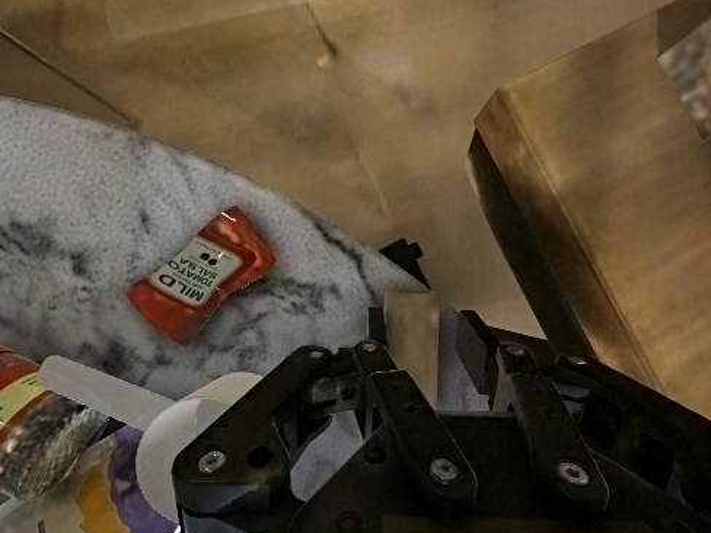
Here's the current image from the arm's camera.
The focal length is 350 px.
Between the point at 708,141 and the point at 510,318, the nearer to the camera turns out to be the point at 708,141.
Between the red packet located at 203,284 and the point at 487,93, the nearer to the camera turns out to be the red packet located at 203,284.
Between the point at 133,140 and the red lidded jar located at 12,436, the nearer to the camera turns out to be the red lidded jar located at 12,436.
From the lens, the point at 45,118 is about 18.5 cm away.
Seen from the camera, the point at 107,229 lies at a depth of 18.2 cm.
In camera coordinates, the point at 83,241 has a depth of 18.1 cm.
